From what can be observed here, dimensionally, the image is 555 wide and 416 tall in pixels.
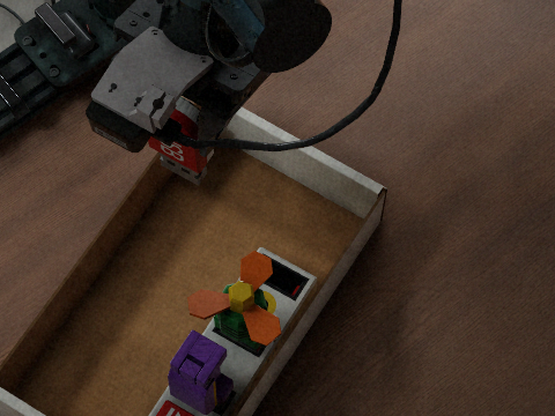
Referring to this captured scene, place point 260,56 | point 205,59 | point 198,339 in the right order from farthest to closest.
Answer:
point 198,339
point 205,59
point 260,56

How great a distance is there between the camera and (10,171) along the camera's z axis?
139.9 centimetres

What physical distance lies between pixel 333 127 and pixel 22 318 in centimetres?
36.1

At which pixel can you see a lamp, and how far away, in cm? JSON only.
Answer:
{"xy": [206, 392], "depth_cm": 121.0}

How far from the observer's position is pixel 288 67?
106.0 centimetres

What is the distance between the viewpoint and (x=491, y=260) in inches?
53.87

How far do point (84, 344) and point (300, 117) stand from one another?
269 mm

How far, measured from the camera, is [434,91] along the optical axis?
1434 mm

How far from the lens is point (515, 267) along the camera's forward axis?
1.366m

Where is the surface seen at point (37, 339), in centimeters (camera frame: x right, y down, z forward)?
(-18.6, 10.2, 130.2)

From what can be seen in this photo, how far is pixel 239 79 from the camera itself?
3.692ft

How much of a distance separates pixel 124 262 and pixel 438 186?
268mm

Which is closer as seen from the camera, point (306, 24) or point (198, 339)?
point (306, 24)

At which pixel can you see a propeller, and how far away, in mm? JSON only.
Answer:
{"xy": [244, 303], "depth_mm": 1225}

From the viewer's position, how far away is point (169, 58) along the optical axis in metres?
1.116

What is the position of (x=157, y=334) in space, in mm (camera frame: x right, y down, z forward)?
(-95, 101, 1335)

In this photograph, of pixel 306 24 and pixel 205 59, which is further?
pixel 205 59

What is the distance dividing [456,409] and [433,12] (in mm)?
364

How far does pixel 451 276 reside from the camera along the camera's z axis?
1362mm
